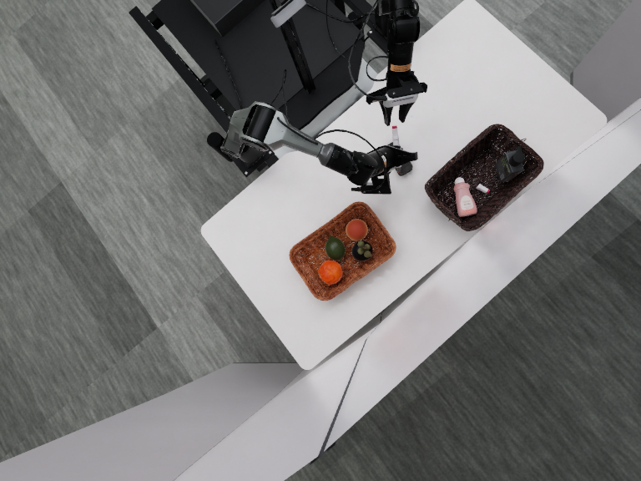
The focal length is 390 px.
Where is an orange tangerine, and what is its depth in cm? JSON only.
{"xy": [326, 275], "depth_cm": 116.4}
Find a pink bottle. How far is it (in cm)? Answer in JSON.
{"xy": [462, 194], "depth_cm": 116.5}
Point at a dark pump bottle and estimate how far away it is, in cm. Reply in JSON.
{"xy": [510, 166], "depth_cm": 108.6}
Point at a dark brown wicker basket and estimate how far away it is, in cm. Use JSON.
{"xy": [475, 150], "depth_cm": 116.9}
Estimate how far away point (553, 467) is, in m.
1.72
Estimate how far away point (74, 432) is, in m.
0.98
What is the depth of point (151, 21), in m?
1.47
